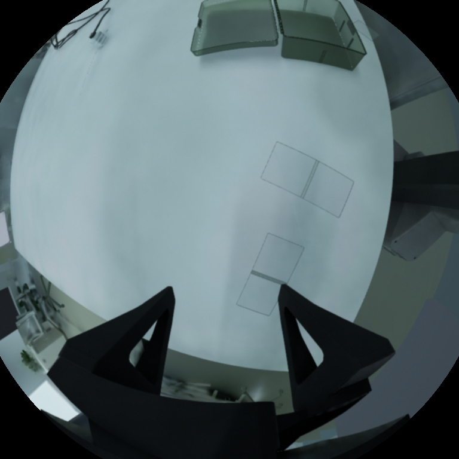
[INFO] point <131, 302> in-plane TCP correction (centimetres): left by 17.8 and down by 15.2
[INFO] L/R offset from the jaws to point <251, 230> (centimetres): right by 2.9
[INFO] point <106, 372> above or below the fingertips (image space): below
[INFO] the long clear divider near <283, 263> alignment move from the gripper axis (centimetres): right by 7.0 and down by 4.4
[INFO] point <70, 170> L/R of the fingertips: left
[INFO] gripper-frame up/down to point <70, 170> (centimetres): up by 8.9
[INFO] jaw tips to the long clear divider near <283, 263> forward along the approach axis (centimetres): 9.6
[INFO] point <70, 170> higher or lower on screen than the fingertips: higher
